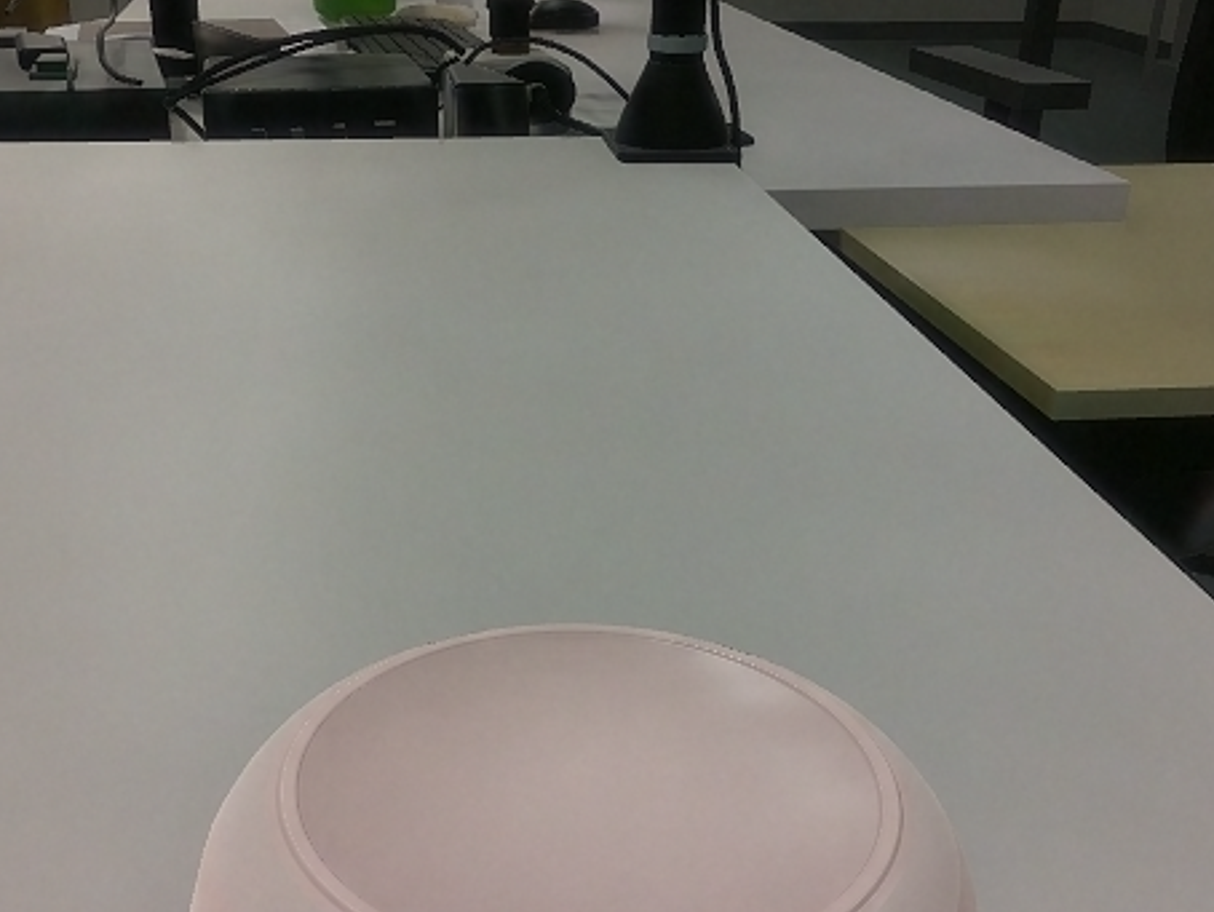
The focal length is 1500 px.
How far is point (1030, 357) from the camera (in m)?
0.682
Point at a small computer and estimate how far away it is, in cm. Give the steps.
Pixel: (332, 94)
Edges: (184, 84), (438, 81)
Size in the image = √((438 - 184)² + (84 - 81)²) = 254 px
True size ≈ 15.0 cm
Depth = focal length × true size / size in the image = 1500 × 15.0 / 254 = 88.6 cm
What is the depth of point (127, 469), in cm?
40.5
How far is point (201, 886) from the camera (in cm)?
18.8
